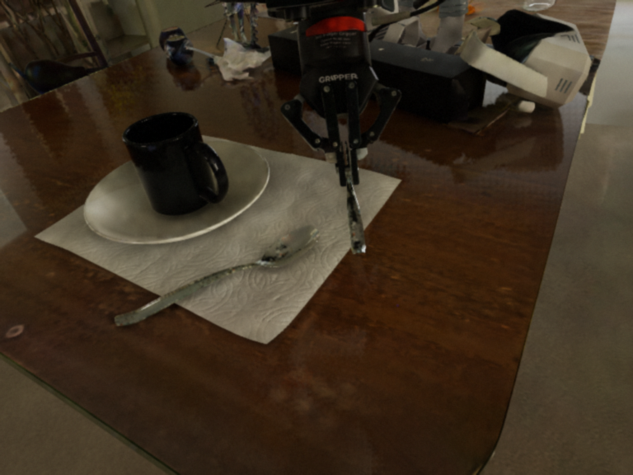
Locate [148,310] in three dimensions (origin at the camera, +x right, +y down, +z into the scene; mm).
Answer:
(-156, 68, 404)

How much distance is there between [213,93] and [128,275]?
50.3cm

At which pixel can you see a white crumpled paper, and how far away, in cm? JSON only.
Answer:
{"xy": [229, 67], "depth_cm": 88.7}

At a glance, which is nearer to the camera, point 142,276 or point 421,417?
point 421,417

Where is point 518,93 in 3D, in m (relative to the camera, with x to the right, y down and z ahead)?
(0.296, -0.211, 0.638)

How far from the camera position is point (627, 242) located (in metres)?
1.529

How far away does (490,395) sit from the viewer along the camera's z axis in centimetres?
31.3

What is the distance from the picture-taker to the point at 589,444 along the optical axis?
3.358ft

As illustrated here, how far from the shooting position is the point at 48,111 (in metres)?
0.850

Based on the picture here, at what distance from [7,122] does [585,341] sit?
59.24 inches

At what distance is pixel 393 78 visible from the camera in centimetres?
67.9

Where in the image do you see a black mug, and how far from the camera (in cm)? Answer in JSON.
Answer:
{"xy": [164, 180], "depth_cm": 47.7}

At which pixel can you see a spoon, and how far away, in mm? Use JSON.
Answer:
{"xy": [277, 253], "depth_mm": 448}

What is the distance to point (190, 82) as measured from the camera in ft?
2.951

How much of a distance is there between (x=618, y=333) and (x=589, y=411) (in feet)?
0.966

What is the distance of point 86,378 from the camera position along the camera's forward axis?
35.9 cm

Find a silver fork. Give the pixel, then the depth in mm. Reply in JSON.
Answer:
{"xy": [355, 242], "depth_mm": 417}

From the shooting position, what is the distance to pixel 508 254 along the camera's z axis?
0.422m

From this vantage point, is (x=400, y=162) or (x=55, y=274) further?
(x=400, y=162)

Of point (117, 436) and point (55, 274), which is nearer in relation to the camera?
point (117, 436)

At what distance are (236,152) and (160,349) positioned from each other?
30.3cm
